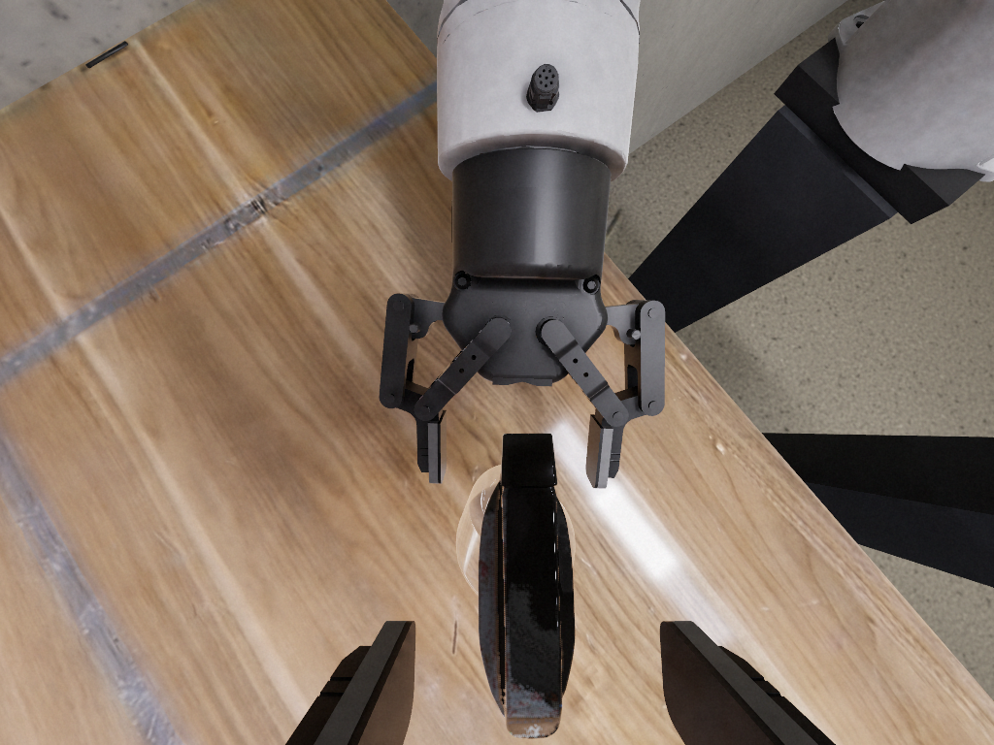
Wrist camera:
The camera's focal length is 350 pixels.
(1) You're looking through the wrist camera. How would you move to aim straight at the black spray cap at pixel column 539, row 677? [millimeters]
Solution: Right: 1 mm / down: 6 mm
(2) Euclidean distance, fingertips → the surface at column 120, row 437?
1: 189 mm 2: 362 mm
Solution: 2: 362 mm
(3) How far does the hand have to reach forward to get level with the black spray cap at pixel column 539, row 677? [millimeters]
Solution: 6 mm
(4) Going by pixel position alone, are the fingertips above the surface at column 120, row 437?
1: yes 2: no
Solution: 2: no
